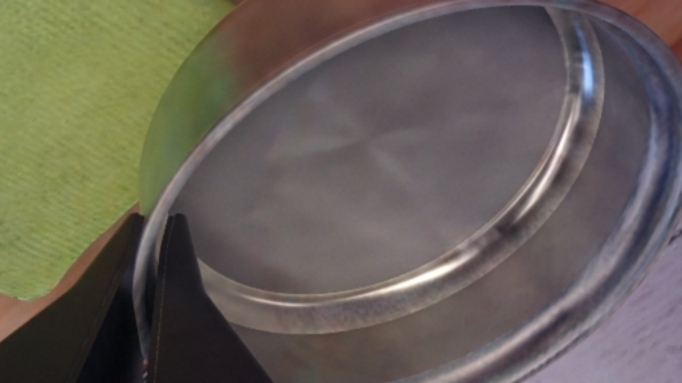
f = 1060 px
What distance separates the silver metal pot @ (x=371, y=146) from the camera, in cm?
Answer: That's 20cm.
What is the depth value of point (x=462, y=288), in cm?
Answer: It's roughly 22cm from the lens.
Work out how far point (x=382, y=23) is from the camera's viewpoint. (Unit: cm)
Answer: Roughly 14cm from the viewpoint.
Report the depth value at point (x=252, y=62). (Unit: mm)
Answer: Depth: 153mm.
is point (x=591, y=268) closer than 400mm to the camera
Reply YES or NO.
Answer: YES
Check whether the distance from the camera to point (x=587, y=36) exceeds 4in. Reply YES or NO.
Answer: YES
